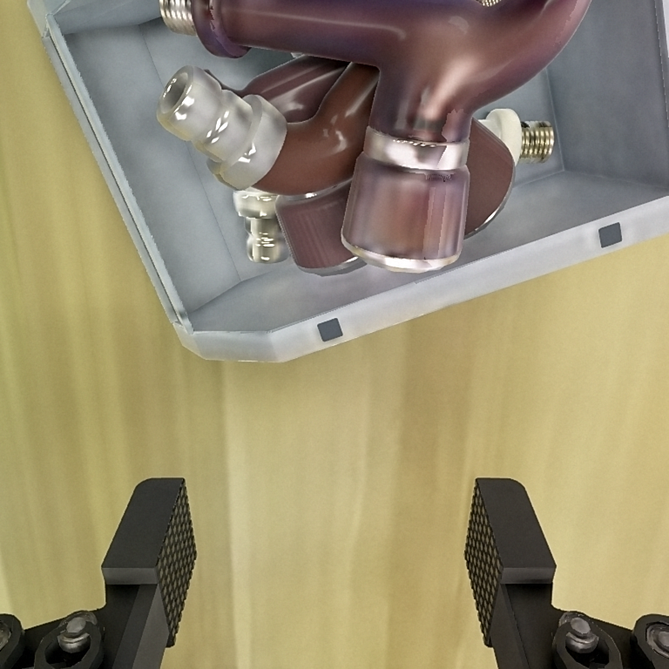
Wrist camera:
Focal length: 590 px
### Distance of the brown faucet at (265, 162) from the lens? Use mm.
~154 millimeters

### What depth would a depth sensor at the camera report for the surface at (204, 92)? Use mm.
~143 millimeters

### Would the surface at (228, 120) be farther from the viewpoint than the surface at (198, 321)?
no

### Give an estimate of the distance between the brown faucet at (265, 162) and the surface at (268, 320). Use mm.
~52 millimeters

